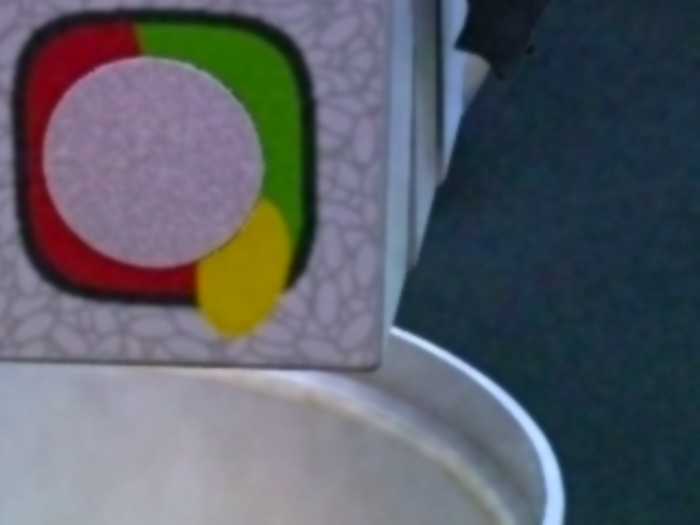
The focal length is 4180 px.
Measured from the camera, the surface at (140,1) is 328 millimetres away.
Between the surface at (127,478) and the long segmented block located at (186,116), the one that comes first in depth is the long segmented block located at (186,116).
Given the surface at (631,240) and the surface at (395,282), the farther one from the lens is the surface at (631,240).
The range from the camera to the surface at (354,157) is 331 millimetres.
